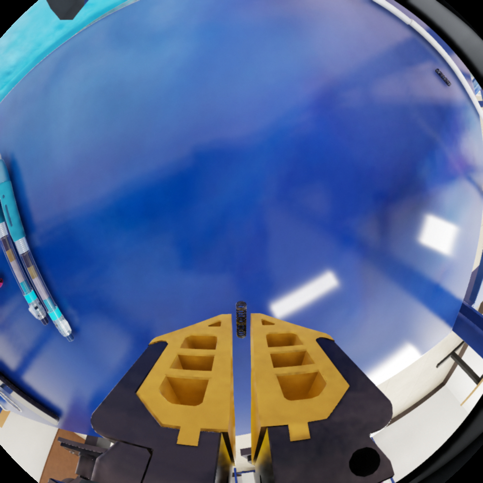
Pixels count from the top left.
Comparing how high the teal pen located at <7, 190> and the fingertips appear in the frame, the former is higher.
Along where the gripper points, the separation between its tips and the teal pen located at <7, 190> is 0.018 meters.
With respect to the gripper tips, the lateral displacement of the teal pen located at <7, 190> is 0.148 meters to the left.
